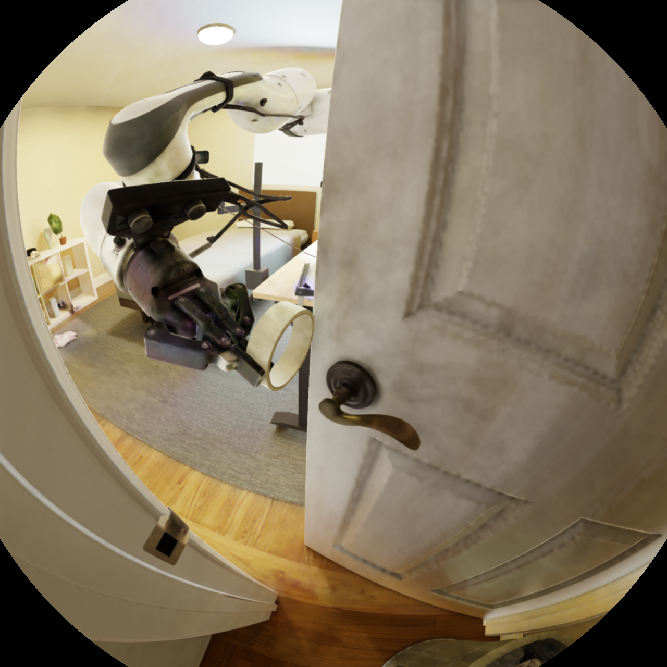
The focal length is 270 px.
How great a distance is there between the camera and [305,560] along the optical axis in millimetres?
755

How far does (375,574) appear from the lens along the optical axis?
2.054 ft

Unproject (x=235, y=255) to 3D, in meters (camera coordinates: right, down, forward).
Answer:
(-0.768, -0.609, 1.958)

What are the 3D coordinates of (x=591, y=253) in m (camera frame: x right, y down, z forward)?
(0.195, -0.060, 0.131)

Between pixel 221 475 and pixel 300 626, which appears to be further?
pixel 221 475

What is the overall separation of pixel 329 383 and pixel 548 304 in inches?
9.97

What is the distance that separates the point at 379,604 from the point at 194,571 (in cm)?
92.6

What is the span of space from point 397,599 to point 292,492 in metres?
0.63

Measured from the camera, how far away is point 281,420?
49.68 inches

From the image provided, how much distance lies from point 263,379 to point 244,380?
1454 mm

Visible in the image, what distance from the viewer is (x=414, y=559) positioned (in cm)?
45.0

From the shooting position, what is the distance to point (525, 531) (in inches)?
10.17

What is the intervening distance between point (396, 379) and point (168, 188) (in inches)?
11.50

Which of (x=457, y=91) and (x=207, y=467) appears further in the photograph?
(x=207, y=467)

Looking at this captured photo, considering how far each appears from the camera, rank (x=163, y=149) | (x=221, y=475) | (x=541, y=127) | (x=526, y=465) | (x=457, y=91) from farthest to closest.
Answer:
(x=221, y=475)
(x=526, y=465)
(x=163, y=149)
(x=457, y=91)
(x=541, y=127)

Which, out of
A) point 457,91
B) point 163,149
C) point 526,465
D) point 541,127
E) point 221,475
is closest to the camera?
point 541,127

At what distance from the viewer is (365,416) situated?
0.26 m

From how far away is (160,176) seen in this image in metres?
0.23

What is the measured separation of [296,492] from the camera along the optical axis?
39.80 inches

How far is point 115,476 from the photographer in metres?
0.09

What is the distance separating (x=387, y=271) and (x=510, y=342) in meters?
0.13

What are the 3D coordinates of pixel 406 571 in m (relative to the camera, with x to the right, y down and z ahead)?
(0.204, 0.669, 0.531)

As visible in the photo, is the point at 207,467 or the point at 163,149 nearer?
the point at 163,149
